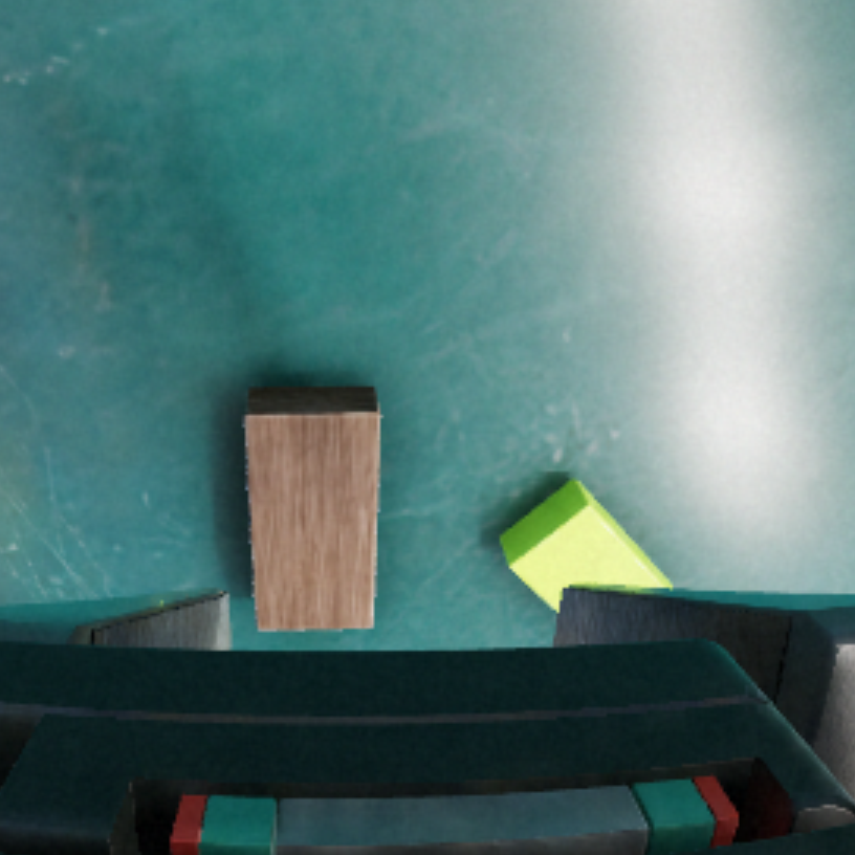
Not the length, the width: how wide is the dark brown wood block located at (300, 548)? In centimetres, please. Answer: 2.8 cm
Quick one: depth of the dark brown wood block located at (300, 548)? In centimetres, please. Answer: 19.1 cm
